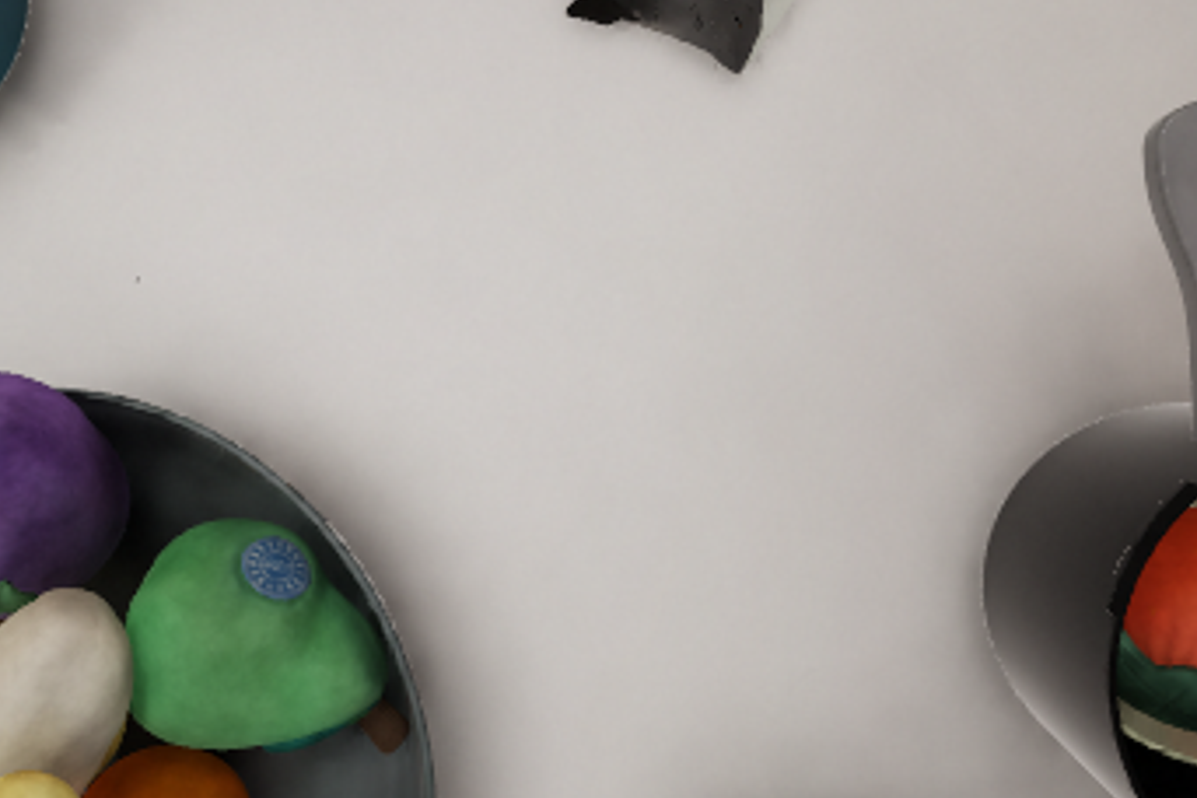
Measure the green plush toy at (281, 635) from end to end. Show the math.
True size: about 7.3 cm
Endpoints: (126, 631), (380, 638)
Size in the image = sqrt((380 - 126)^2 + (638 - 631)^2) = 254 px
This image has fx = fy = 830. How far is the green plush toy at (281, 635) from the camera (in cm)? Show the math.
Distance from the camera = focal length * true size / size in the image = 830 * 7.3 / 254 = 23.9 cm
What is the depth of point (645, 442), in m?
0.268
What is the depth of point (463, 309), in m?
0.279
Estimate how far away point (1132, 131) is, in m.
0.247
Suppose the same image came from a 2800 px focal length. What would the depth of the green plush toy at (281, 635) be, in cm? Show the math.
Distance from the camera = focal length * true size / size in the image = 2800 * 7.3 / 254 = 80.5 cm
